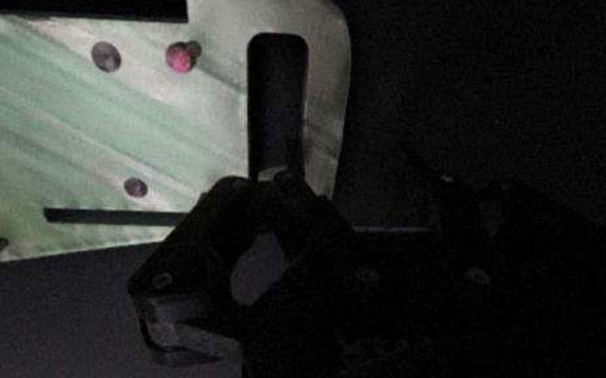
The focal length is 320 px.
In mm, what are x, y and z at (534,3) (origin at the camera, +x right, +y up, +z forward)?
(110, 89, 159)

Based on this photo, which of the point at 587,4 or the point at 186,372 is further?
the point at 186,372

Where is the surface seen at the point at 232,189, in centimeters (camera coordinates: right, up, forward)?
(-2.5, 0.0, 11.1)

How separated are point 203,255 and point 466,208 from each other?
0.078 m

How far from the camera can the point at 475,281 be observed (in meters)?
0.075

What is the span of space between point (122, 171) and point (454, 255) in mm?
163

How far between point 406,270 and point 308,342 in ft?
0.110

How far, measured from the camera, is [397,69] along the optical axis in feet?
0.562

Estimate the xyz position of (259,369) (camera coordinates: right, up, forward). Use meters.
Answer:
(-0.009, -0.035, 0.063)

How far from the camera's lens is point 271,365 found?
0.206ft

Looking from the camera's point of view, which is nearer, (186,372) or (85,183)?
(85,183)

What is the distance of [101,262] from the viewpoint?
0.754ft

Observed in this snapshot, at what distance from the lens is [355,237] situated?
0.086 meters

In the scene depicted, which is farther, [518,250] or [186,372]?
[186,372]

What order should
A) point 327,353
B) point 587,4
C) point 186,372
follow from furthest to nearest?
1. point 186,372
2. point 587,4
3. point 327,353

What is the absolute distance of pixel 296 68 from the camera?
167 millimetres

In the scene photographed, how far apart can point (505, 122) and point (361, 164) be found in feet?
0.275

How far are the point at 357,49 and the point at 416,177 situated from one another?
7.5 centimetres

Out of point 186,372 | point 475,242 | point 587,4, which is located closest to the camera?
point 475,242

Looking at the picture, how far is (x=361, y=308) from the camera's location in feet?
0.234

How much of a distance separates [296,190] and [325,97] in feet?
0.207

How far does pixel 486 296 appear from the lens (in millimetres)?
72

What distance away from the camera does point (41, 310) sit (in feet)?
0.832
